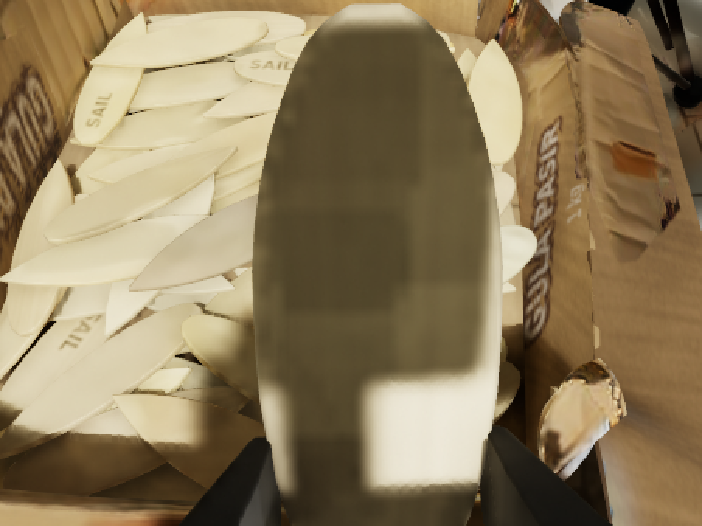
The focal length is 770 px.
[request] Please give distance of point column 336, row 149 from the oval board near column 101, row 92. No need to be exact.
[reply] About 41 centimetres apart.
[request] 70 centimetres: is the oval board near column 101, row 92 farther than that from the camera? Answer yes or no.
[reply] No.
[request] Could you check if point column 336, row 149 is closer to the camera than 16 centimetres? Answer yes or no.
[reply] Yes.
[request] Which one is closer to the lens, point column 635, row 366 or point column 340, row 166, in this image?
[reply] It's point column 340, row 166.
